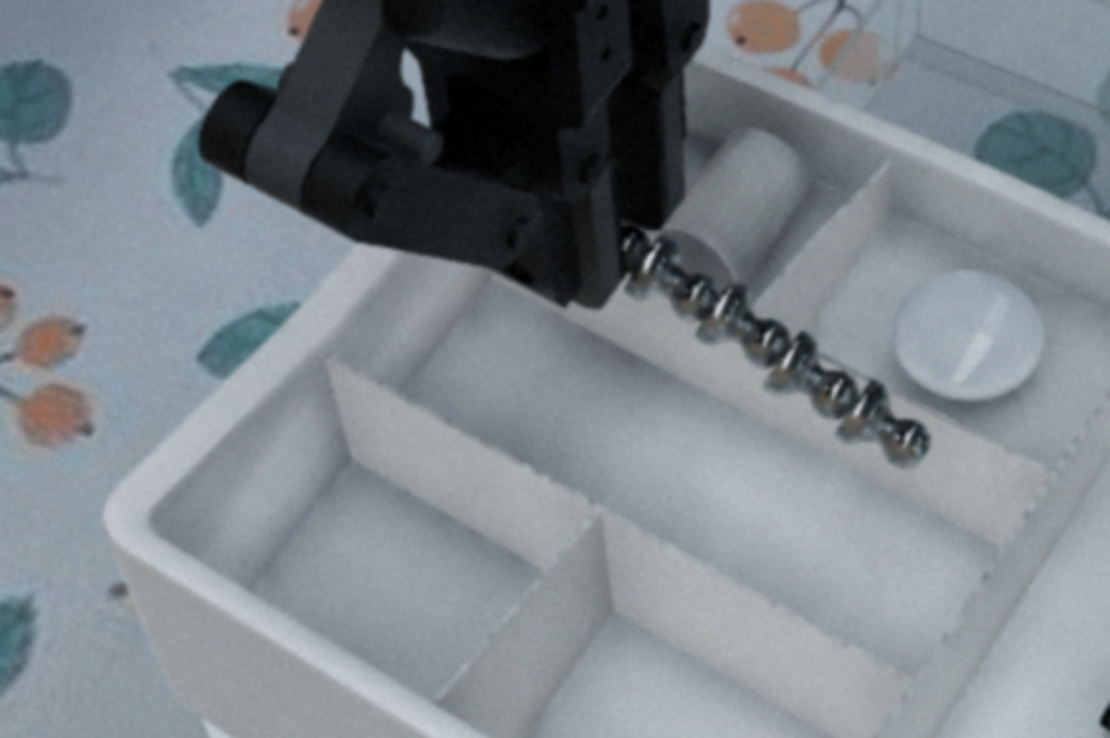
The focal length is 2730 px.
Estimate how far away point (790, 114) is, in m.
0.516
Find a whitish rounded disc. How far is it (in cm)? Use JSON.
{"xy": [951, 347], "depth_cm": 49.2}
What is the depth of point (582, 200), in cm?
41.1
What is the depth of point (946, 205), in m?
0.508
